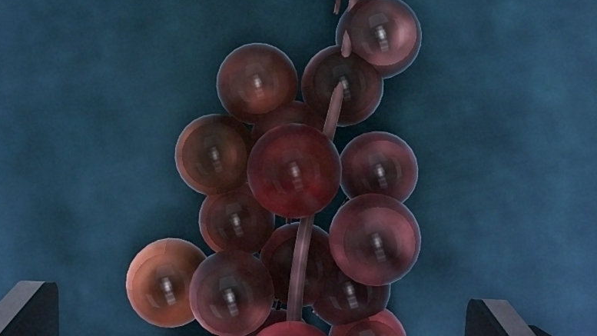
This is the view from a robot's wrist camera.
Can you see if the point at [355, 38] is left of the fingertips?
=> nope
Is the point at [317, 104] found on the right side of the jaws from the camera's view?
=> yep
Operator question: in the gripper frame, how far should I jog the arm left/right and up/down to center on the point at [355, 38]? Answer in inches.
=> It's 0.8 inches to the right and 2.4 inches up.
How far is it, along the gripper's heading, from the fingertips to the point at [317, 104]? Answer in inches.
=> Around 0.6 inches to go.
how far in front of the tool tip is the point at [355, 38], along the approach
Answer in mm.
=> Something like 17 millimeters.
